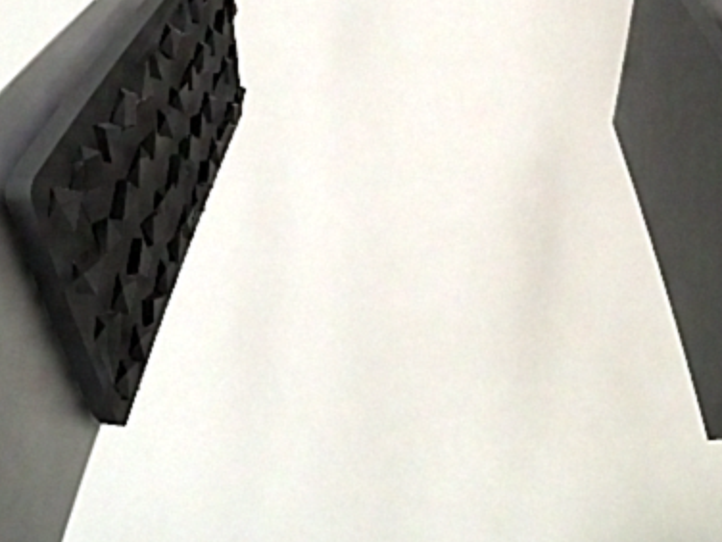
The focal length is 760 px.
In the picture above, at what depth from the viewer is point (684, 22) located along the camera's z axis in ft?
0.204

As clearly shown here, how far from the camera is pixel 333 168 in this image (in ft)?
0.494

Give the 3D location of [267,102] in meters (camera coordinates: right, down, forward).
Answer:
(-0.019, -0.033, 0.148)

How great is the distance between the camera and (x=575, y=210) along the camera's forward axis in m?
0.148

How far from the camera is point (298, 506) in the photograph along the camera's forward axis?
173mm

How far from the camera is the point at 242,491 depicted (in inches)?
6.84

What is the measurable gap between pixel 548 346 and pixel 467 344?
17 mm

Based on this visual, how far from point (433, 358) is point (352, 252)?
2.8 centimetres

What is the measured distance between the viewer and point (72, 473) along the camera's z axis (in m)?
0.054

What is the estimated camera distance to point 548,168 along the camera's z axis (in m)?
0.146

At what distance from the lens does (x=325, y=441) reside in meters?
0.168

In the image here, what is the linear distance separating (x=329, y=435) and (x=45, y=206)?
0.129 meters

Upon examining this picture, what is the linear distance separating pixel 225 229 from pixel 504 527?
0.093 metres

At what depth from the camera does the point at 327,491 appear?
0.171 metres

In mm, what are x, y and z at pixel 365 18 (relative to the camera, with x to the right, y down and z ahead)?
(1, -49, 142)

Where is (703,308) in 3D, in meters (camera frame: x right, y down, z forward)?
(0.028, 0.004, 0.058)
